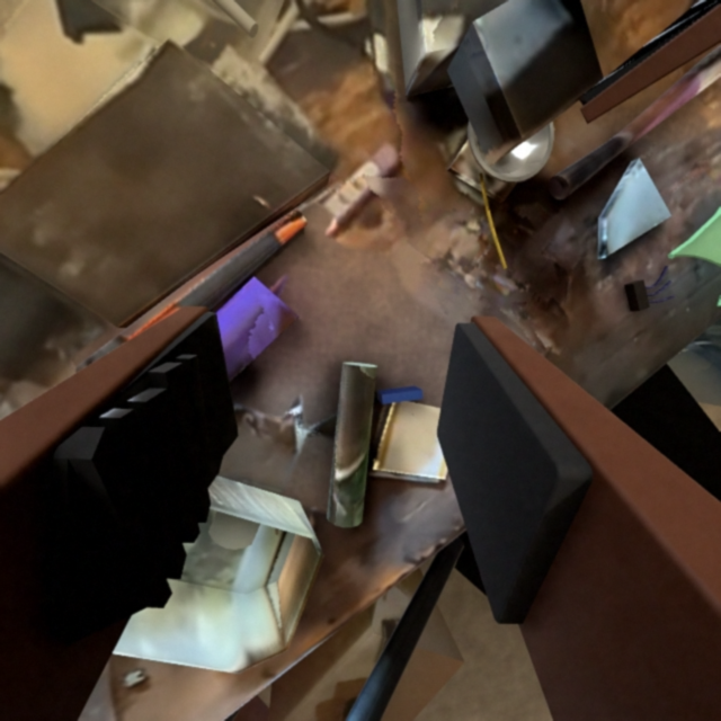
Query: In the gripper's own coordinates, how far up or down is the flat brown block near (132, 178) from its approach axis?
a: up: 34 mm b: down: 34 mm
Result: a
Query: With 93 mm more along my pointing direction, would I still be short of the purple rectangular block near (260, 318)?
a: No b: Yes
Result: a
Query: need to line the fingers up with the long black bar near (391, 670), which way, left or right?
a: left b: right
Result: b
Query: How far away from the fingertips is the long stick near (575, 176)?
a: 647 mm b: 315 mm c: 154 mm d: 75 mm
Result: c
Query: Quick check: fingertips to the long black bar near (391, 670), along the approach axis, how far?
a: 20 mm b: 10 mm
Result: b
Query: What's the depth of the flat brown block near (132, 178) in this frame?
a: 122 mm b: 239 mm
Result: a
Query: Work out how far the gripper fingertips are from the spot at pixel (69, 172).
a: 129 mm b: 282 mm c: 59 mm
Result: a
